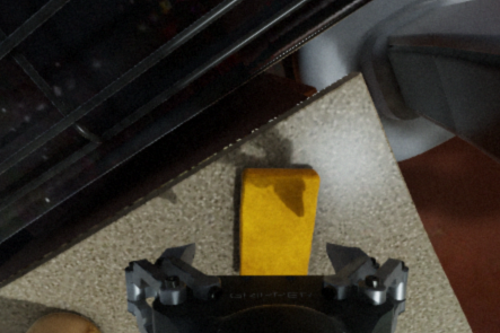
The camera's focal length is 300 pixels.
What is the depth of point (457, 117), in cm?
52.0
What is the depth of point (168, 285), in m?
0.115
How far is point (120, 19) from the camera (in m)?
0.241
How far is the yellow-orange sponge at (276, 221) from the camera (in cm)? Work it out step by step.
Actual size ≈ 6.3 cm
Edges: (239, 221), (314, 221)
Apparent size = 314 - 239 = 75 px
Distance = focal length × actual size / apparent size = 300 × 6.3 / 75 = 25.2 cm
